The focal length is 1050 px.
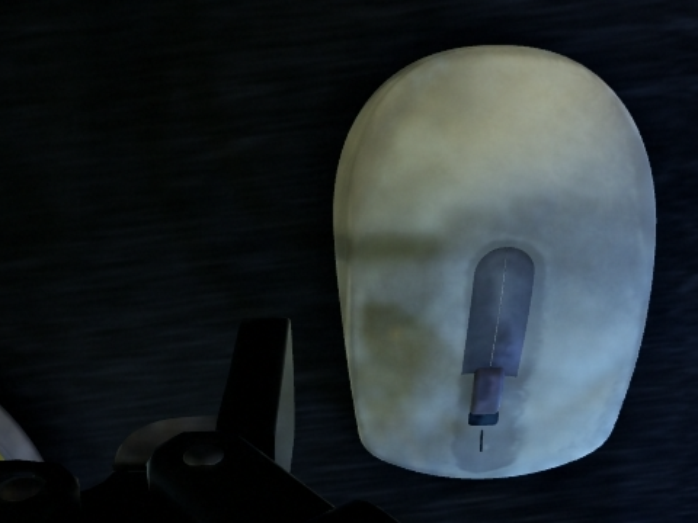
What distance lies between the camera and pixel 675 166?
0.215m

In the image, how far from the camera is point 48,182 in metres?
0.217

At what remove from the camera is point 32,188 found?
217 mm

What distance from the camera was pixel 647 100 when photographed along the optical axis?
0.691 feet

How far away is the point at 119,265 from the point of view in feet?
0.733

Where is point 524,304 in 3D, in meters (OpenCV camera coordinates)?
(0.032, 0.008, 0.190)

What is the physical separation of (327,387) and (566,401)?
0.055m

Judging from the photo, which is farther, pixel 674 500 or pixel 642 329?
pixel 674 500

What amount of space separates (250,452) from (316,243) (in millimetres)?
110

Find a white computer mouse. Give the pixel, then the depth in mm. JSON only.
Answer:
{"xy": [528, 154], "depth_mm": 183}

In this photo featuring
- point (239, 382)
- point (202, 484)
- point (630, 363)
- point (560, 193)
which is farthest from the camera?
point (630, 363)

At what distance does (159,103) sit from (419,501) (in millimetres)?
109

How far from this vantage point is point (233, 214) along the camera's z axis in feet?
0.720

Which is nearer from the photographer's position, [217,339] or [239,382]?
[239,382]

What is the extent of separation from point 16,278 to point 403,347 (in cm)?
8.6

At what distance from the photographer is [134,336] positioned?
0.752 feet

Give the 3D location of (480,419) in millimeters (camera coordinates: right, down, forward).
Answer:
(26, 31, 206)

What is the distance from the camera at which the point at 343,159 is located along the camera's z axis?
198 millimetres
